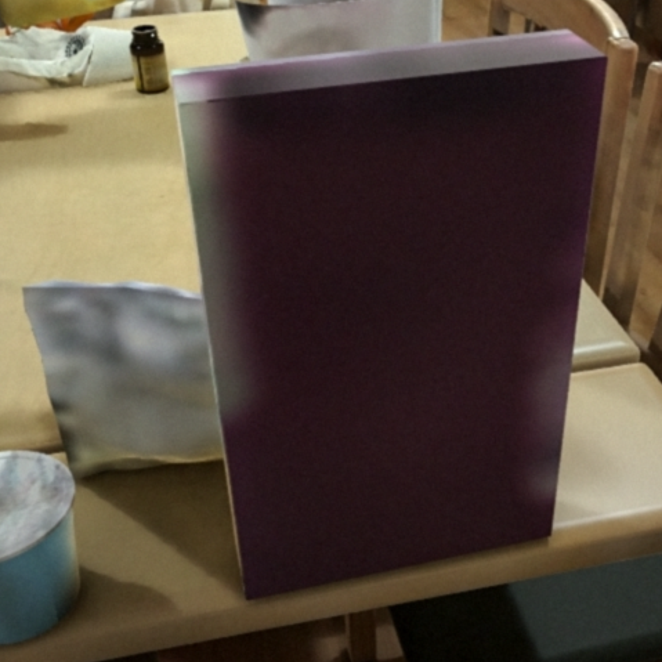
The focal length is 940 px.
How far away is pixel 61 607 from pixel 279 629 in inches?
38.06

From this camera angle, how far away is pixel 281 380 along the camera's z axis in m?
0.500

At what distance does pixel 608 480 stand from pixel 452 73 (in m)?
0.353

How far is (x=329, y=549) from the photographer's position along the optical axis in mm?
579

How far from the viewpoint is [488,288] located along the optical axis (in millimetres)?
496

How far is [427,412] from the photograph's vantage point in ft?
1.755

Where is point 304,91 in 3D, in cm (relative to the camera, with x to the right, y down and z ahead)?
(-1.2, -10.6, 41.4)

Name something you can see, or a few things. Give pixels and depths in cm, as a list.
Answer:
- purple box (426, 404): 53.1 cm
- dark open pill bottle (147, 55): 127.8 cm
- white cap (44, 65): 134.1 cm

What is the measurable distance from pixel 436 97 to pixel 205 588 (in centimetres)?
34.3

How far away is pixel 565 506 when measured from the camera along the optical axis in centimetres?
64.2

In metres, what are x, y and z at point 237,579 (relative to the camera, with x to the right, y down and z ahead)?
(-0.059, 0.157, 0.604)

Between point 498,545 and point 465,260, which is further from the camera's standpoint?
point 498,545

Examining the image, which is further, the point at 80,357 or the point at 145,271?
the point at 145,271

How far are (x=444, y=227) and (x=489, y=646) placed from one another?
22.05 inches

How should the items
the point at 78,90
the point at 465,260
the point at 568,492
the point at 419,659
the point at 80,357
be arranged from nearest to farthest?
the point at 465,260 < the point at 80,357 < the point at 568,492 < the point at 419,659 < the point at 78,90

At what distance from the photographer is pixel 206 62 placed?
4.652 ft

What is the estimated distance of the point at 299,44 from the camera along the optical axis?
0.676 metres

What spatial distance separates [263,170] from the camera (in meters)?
0.431
